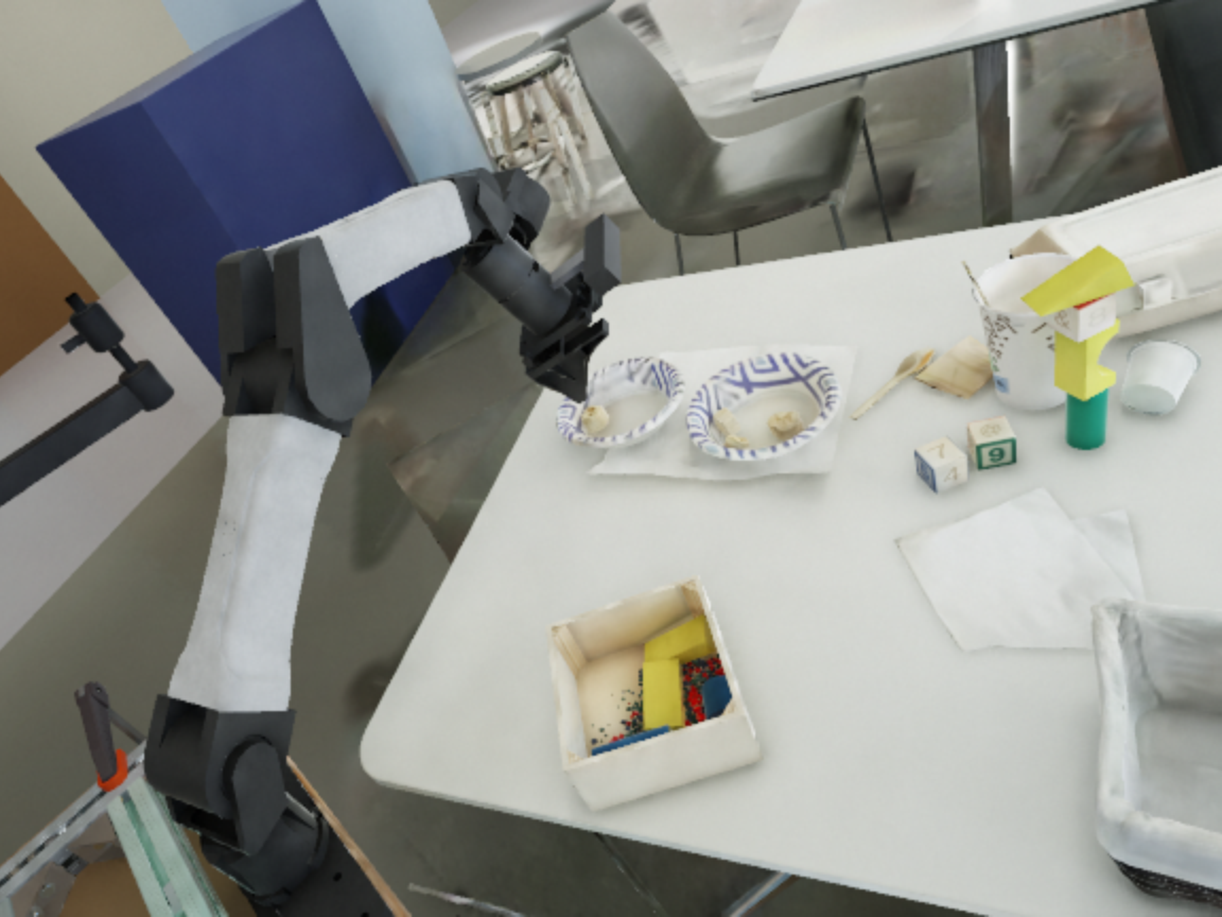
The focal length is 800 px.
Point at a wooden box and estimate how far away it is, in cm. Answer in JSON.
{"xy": [607, 635], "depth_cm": 67.0}
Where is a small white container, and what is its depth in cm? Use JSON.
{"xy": [1167, 370], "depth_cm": 64.3}
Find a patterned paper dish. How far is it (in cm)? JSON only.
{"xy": [752, 385], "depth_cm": 85.9}
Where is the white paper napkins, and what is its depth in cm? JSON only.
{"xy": [1017, 584], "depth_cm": 59.7}
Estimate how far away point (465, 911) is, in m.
1.333
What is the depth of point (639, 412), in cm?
92.6
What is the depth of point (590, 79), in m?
1.731
